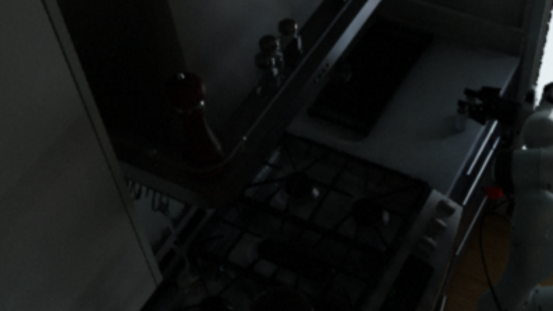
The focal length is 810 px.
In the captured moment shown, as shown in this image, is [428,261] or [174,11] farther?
[428,261]

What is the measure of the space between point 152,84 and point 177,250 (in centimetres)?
86.8

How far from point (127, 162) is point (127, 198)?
7.1 cm

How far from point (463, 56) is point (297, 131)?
648 millimetres

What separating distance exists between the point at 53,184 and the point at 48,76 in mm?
182

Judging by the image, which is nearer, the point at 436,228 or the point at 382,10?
the point at 436,228

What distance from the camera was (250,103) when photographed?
5.150ft

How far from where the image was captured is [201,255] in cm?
230.3

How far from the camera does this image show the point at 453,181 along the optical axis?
2.403m

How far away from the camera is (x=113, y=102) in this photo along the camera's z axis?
1552mm

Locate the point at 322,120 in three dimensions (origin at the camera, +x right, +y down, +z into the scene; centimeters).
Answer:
(14.9, -11.2, 261.5)

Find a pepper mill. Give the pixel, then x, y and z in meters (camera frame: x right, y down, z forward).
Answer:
(185, 88), at (-0.142, -0.106, 1.314)

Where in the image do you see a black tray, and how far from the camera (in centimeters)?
(390, 67), 270.7 centimeters

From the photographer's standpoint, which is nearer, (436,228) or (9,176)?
(9,176)

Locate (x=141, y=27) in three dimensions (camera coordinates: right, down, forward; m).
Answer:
(-0.237, -0.226, 1.475)

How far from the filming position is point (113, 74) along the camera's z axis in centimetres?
153.4

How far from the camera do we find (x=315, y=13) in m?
1.726

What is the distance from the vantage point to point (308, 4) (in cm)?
171.6

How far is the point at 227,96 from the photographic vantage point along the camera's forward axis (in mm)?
1548
